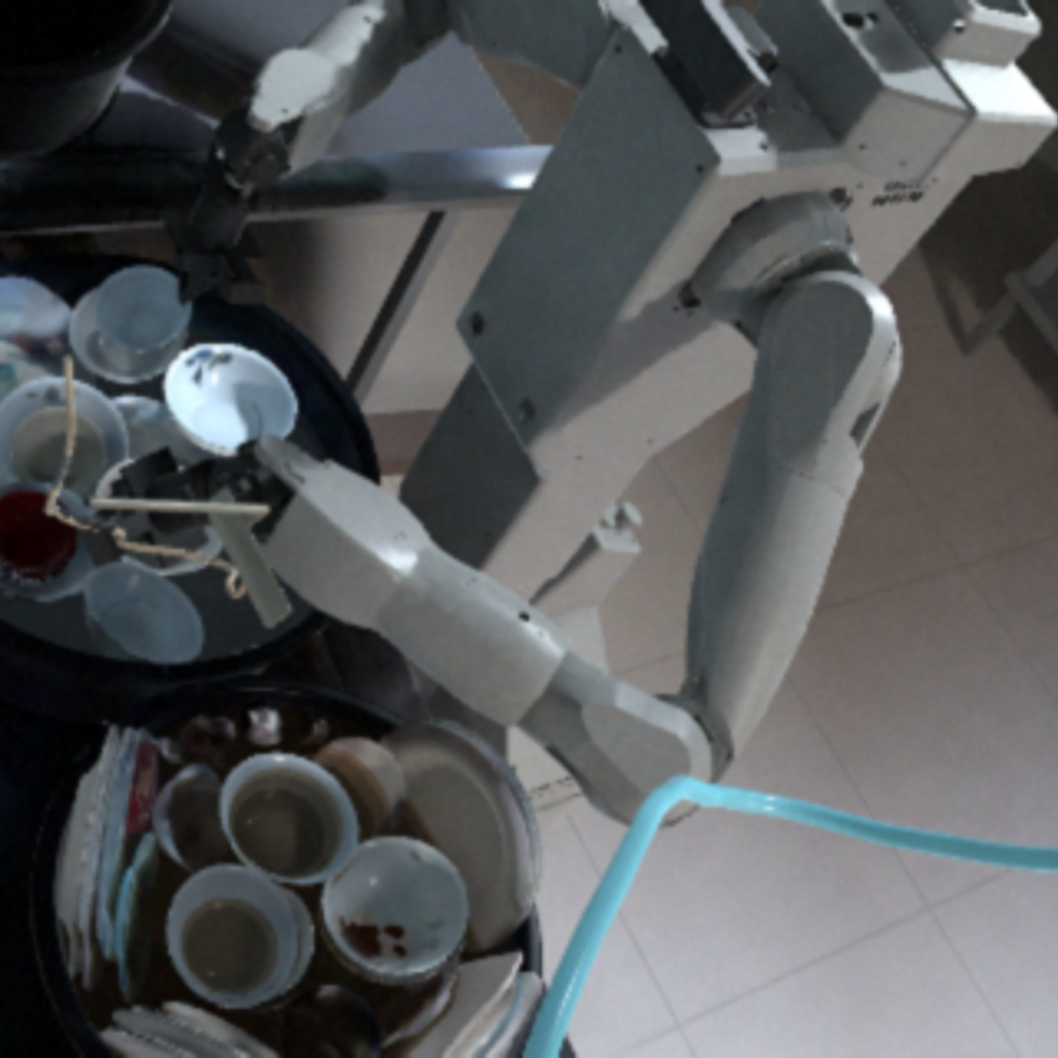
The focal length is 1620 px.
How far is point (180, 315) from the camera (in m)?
1.851
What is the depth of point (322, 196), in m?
2.170
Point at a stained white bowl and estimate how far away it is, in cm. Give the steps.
Position in the image: (388, 897)
Opposite edges: (347, 955), (445, 856)
Size in the image = √((445 - 347)² + (955 - 856)²) = 139 px
Actual size ≈ 14.2 cm
Distance = focal length × actual size / size in the image = 1620 × 14.2 / 139 = 165.5 cm
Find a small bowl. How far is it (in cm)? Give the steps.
Position in the image: (140, 302)
Opposite edges: (99, 332), (177, 288)
Size in the image = √((177 - 99)² + (332 - 288)²) = 90 px
Actual size ≈ 10.5 cm
Distance = focal length × actual size / size in the image = 1620 × 10.5 / 90 = 189.0 cm
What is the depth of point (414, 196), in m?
2.241
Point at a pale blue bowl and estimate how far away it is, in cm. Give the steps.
Position in the image: (133, 643)
Opposite edges: (85, 611), (195, 611)
Size in the image = 195 - 85 = 110 px
Actual size ≈ 11.6 cm
Distance = focal length × actual size / size in the image = 1620 × 11.6 / 110 = 170.8 cm
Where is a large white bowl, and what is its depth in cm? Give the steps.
Position in the image: (213, 391)
Opposite edges: (172, 413), (283, 378)
Size in the image = √((283 - 172)² + (413 - 378)²) = 116 px
Actual size ≈ 13.9 cm
Distance = focal length × actual size / size in the image = 1620 × 13.9 / 116 = 194.1 cm
